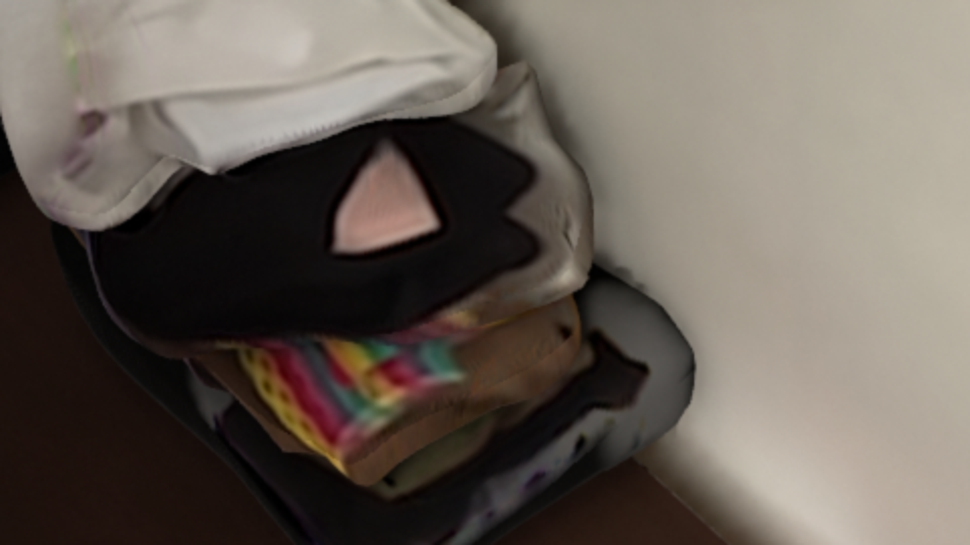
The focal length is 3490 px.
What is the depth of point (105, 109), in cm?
129.1
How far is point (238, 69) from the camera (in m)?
1.299
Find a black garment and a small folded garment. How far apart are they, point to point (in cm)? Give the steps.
Black garment: pixel (220, 250), depth ~ 131.7 cm
Small folded garment: pixel (312, 389), depth ~ 134.5 cm
Difference in the image plane ~ 6.1 cm
Depth difference = 134.5 - 131.7 = 2.8 cm
Total distance = sqrt(difference in the image plane**2 + depth difference**2) = sqrt(6.1**2 + 2.8**2) = 6.7 cm
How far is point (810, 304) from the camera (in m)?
1.302
